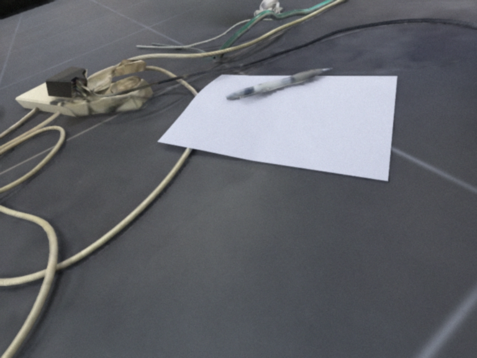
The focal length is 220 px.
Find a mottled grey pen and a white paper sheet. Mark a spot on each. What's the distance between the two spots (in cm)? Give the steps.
Mottled grey pen: at (244, 91), depth ~ 29.3 cm
White paper sheet: at (347, 132), depth ~ 22.3 cm
Offset across the image ~ 12.4 cm
Depth offset = 29.3 - 22.3 = 7.0 cm
Distance = sqrt(offset across the image**2 + depth offset**2) = sqrt(12.4**2 + 7.0**2) = 14.2 cm
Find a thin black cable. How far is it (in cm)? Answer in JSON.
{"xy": [456, 21], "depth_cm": 31.4}
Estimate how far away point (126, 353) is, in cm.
14.2
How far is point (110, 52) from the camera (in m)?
0.560
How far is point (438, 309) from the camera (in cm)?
12.6
